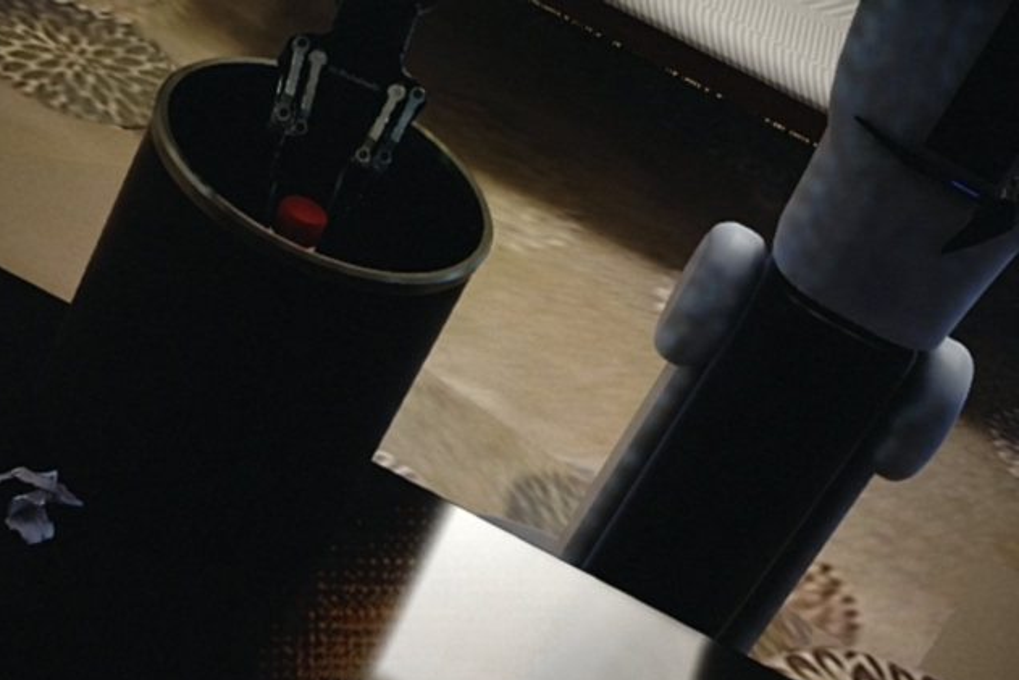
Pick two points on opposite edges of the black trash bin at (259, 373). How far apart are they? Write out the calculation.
Real span ≈ 21.4 cm
Opposite edges: (95, 248), (411, 386)
Apparent span = √((411 − 95)² + (386 − 248)²) = 345 px
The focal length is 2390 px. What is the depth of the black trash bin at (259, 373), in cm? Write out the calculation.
Depth = focal length × real span / apparent span = 2390 × 21.4 / 345 = 148.2 cm
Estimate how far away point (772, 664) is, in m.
3.142
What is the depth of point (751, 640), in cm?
232.4
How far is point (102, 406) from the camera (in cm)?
148.0
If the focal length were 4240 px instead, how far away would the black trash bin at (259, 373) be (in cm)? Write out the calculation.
Depth = focal length × real span / apparent span = 4240 × 21.4 / 345 = 263.0 cm
